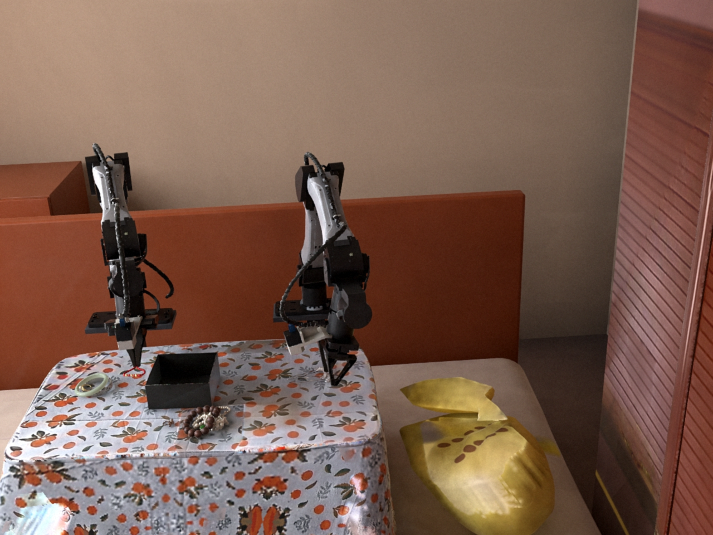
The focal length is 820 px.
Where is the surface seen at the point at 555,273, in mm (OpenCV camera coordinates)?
(836, 27, 3442)

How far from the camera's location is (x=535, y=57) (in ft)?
10.13

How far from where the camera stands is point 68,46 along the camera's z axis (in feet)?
9.72

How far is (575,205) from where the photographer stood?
10.927ft

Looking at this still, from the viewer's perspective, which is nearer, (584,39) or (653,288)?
(653,288)

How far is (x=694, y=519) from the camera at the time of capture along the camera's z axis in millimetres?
1396

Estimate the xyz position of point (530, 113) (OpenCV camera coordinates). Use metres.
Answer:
(0.673, -0.594, 3.172)

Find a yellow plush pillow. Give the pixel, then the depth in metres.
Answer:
(489,492), 1.552 metres

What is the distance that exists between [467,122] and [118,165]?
5.630 ft

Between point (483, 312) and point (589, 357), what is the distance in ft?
3.85

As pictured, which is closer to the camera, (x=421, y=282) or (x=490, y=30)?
(x=421, y=282)

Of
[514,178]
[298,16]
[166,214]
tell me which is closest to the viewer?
[166,214]

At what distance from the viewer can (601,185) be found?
10.843 feet

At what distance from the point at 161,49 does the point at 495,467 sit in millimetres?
2087

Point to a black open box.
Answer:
[182, 381]

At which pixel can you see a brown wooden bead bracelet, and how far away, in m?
(205, 432), 1.579 m

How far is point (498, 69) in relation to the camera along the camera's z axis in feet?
10.16

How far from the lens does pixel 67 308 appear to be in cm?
230.5

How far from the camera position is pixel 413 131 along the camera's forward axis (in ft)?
10.39

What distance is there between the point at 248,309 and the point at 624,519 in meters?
1.13
